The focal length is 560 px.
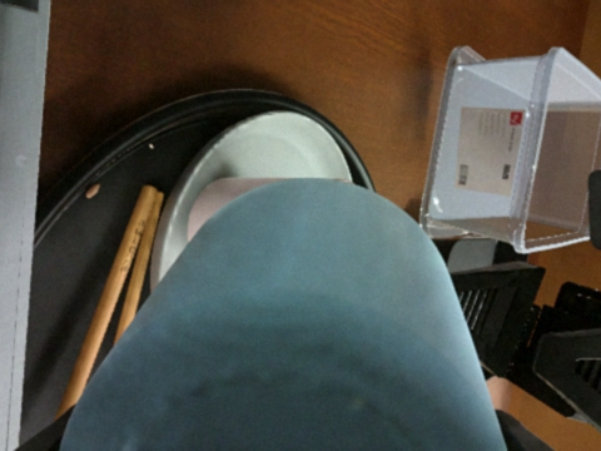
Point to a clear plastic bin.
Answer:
(520, 137)

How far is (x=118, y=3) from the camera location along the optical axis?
26.9cm

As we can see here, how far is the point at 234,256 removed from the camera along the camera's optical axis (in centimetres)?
8.1

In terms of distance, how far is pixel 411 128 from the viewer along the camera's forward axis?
0.52 m

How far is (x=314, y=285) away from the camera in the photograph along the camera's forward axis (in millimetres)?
67

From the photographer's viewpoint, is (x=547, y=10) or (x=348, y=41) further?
(x=547, y=10)

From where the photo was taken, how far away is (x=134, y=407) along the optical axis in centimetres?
6.3

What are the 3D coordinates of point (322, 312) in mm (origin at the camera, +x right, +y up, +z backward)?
(2, -10, -62)

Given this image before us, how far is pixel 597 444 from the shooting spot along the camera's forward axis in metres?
0.90

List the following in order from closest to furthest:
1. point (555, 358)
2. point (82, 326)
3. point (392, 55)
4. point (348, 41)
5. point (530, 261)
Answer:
point (555, 358) → point (82, 326) → point (348, 41) → point (392, 55) → point (530, 261)

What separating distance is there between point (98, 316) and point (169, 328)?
22.8cm

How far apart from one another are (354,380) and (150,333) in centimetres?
2.4

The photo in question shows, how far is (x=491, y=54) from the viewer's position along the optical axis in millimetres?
642

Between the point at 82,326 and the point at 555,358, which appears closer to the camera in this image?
the point at 555,358

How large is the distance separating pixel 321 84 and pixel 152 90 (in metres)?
0.15

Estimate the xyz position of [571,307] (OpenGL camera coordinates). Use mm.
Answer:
(151, -46, -313)

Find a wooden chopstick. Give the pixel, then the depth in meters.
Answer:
(87, 358), 0.268 meters

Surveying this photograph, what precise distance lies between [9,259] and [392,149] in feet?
1.31

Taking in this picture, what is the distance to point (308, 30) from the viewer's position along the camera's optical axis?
0.38m
